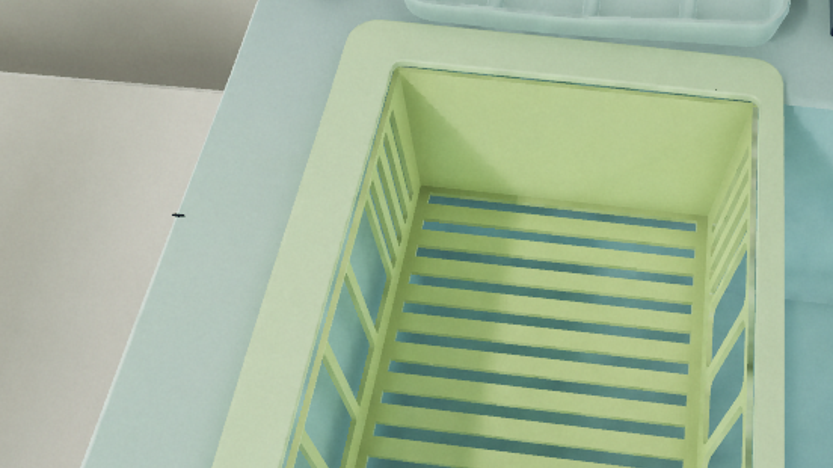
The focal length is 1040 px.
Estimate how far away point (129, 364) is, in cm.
25.2
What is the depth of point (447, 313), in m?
0.371
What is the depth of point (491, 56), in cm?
30.3
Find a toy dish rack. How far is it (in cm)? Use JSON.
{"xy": [622, 159], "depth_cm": 32.6}
